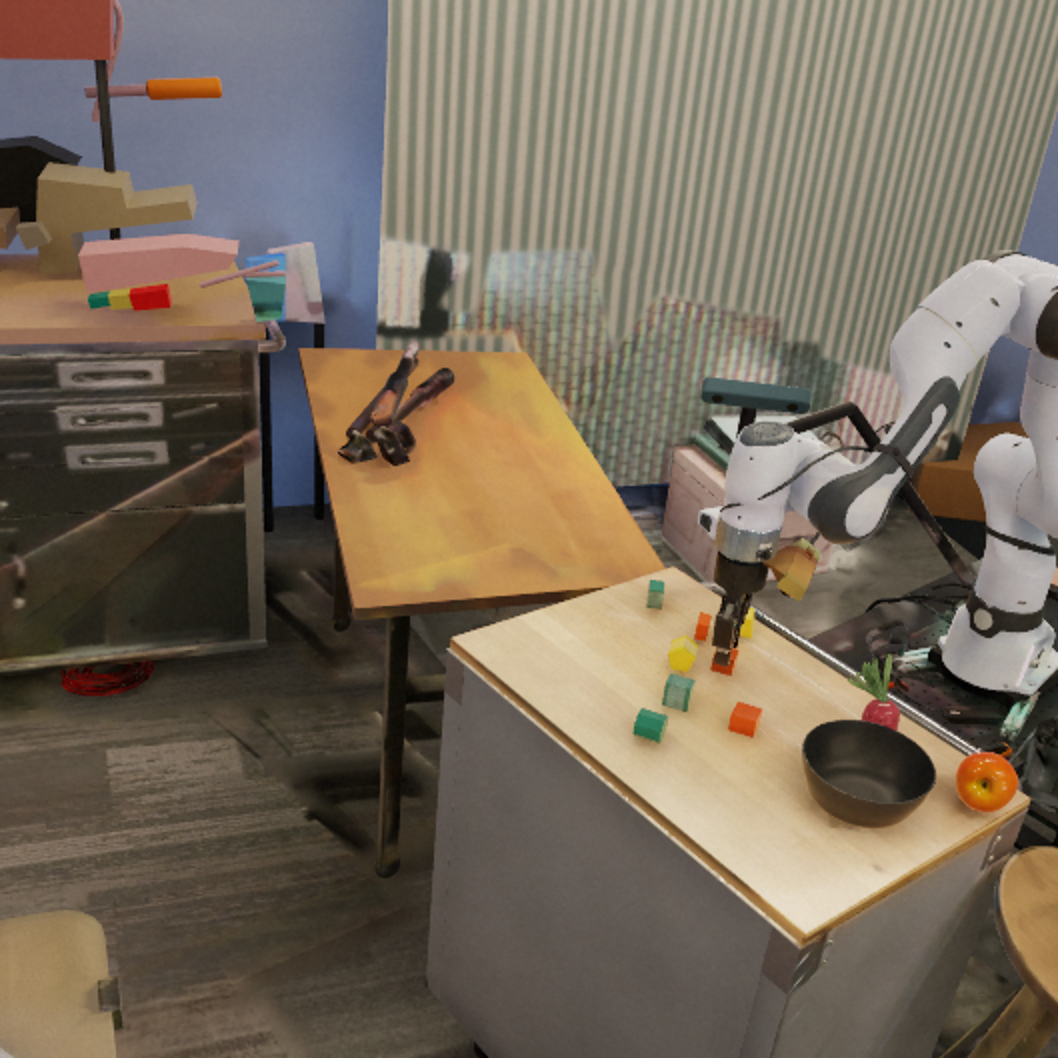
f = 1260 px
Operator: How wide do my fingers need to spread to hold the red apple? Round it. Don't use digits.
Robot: eight centimetres
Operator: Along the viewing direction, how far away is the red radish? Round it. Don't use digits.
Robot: one hundred seventy-two centimetres
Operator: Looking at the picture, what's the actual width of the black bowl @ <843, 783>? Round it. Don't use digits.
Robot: seventeen centimetres
